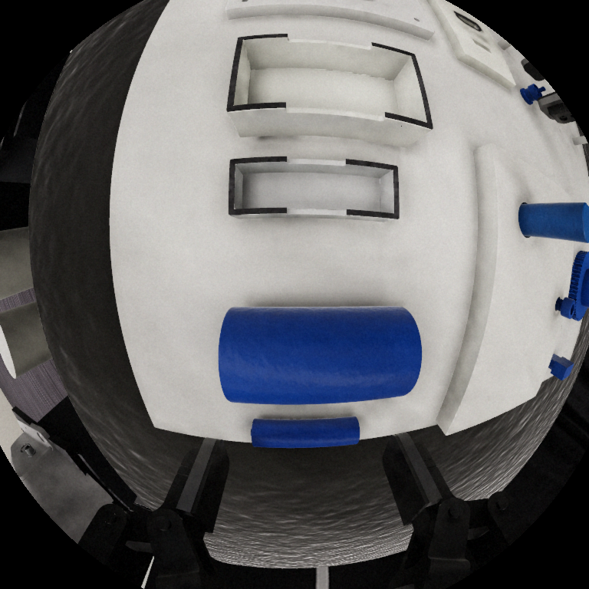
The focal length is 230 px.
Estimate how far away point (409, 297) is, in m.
0.085
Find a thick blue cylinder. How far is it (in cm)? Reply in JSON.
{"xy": [258, 340], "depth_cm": 5.8}
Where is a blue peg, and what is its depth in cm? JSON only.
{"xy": [528, 218], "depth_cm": 5.7}
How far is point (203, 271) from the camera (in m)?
0.082
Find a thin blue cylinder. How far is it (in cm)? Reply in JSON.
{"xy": [305, 434], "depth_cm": 8.7}
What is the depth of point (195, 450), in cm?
7.1
